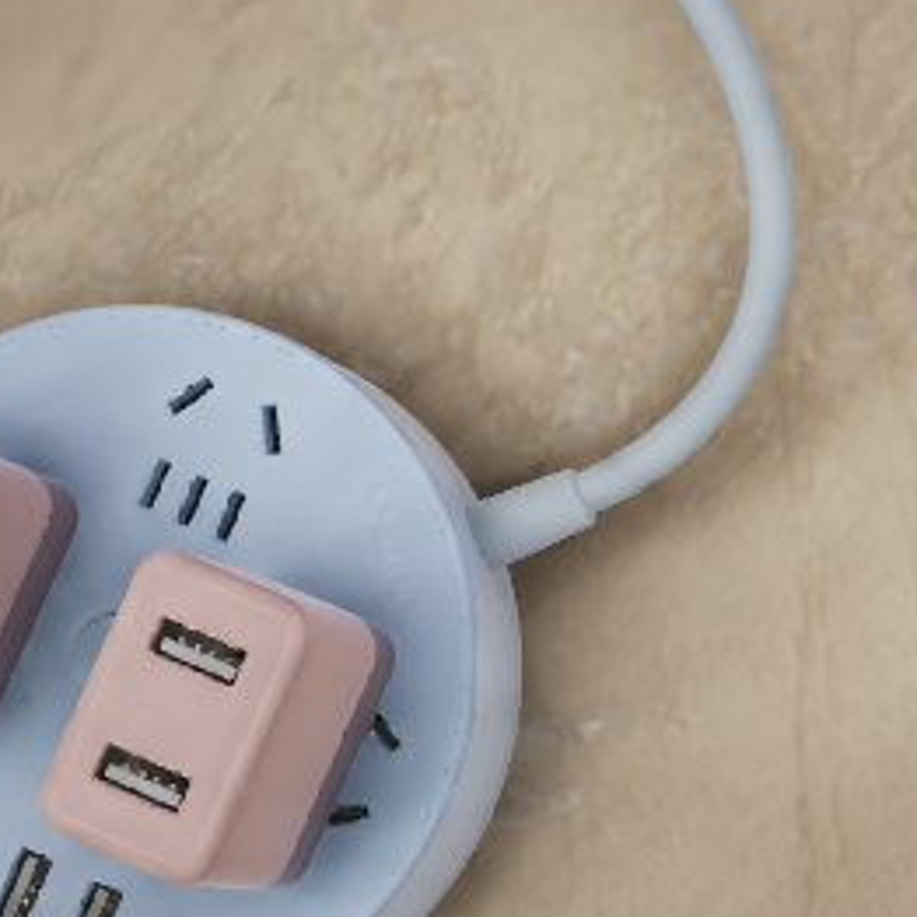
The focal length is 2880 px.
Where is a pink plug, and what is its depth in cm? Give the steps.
Pixel: (239, 768)
Opposite edges: (154, 874), (281, 581)
Size in the image = √((281 − 154)² + (874 − 581)²) = 319 px
True size ≈ 4.3 cm
Depth = focal length × true size / size in the image = 2880 × 4.3 / 319 = 38.8 cm
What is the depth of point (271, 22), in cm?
46.5
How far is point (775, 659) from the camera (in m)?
0.444
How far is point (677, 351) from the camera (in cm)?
45.1
